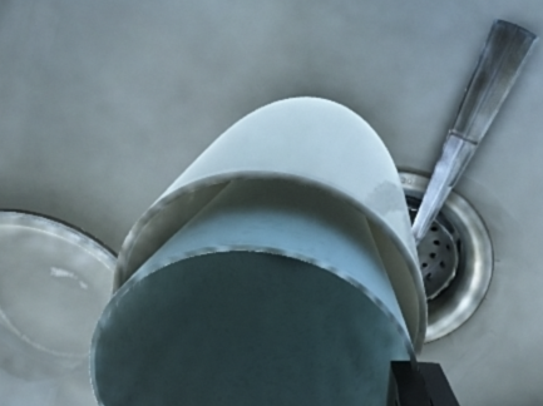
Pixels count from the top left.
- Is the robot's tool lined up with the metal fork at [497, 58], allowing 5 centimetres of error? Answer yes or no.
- No.
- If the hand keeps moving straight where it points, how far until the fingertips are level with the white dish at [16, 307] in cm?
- Approximately 19.2 centimetres.
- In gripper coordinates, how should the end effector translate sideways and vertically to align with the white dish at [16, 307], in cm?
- Left by 20.4 centimetres; down by 3.6 centimetres.
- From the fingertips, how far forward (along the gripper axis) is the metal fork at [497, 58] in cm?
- Approximately 14.1 centimetres.
